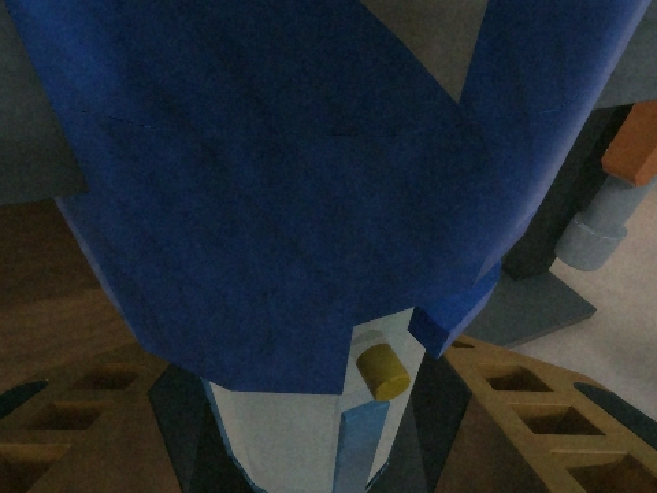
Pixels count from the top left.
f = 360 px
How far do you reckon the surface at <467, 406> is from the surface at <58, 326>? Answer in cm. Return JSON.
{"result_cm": 11.2}

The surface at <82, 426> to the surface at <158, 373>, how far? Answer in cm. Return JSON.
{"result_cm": 1.5}

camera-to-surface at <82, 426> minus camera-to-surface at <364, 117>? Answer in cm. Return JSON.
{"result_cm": 4.2}

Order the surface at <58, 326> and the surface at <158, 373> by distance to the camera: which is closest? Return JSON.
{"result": "surface at <158, 373>"}

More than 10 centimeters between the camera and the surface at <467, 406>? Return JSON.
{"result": false}

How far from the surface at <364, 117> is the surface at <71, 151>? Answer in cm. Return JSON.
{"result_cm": 2.0}

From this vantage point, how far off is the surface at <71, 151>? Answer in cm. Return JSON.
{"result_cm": 2.4}

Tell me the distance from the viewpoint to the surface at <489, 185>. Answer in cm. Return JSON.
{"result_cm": 2.6}

